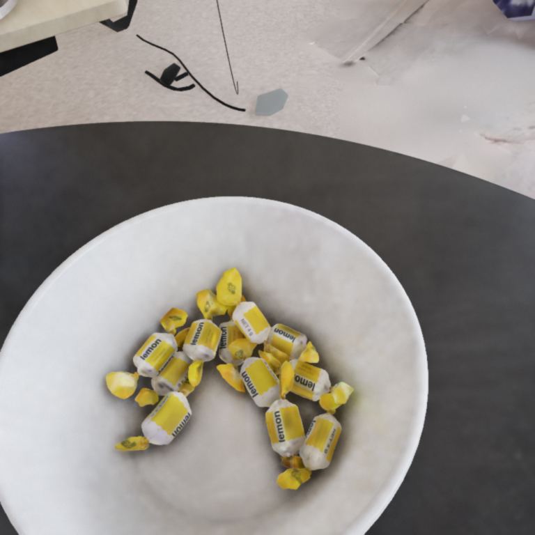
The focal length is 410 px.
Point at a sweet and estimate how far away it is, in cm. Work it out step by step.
Pixel: (280, 416)
Opposite edges: (266, 419), (299, 414)
Size in the image = sqrt((299 - 266)^2 + (419 - 414)^2) = 33 px
Physical size ≈ 1.6 cm
Distance from the camera = focal length * physical size / size in the image = 410 * 1.6 / 33 = 19.9 cm
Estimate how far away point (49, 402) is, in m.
0.170
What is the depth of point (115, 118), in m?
1.749
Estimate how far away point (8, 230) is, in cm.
31.1
